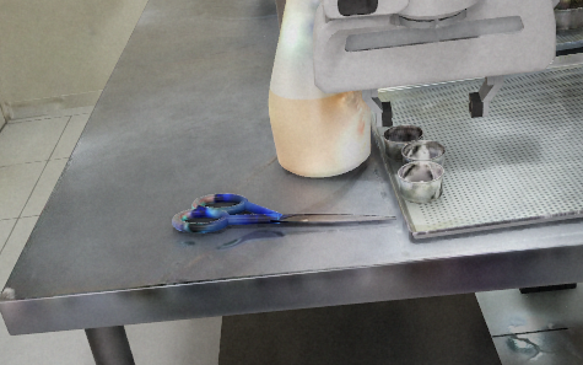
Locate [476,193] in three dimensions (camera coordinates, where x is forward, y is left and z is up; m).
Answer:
(0.720, -0.173, -0.010)

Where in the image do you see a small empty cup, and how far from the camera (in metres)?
(427, 180), 0.743 metres

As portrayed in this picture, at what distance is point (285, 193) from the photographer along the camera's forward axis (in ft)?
2.53

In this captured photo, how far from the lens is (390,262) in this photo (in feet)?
2.12

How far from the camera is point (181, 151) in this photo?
887mm

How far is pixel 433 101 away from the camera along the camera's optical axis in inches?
35.97

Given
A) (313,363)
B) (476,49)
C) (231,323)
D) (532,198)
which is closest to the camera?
(476,49)

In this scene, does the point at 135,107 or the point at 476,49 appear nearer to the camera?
the point at 476,49

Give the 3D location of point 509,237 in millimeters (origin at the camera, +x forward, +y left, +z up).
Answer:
(656, -186, -47)

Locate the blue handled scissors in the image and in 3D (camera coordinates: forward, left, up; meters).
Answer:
(270, 215), at (0.717, 0.020, -0.031)

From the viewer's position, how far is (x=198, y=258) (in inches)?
27.00

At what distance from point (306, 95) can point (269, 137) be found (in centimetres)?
15.5

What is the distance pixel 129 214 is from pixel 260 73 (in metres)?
0.38

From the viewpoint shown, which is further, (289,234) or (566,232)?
(289,234)

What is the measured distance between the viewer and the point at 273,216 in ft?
2.35

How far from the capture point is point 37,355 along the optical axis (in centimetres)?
201.9

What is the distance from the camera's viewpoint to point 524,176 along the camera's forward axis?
737 mm

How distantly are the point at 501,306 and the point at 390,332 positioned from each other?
1.746 ft

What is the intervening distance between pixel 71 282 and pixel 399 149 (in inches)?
13.67
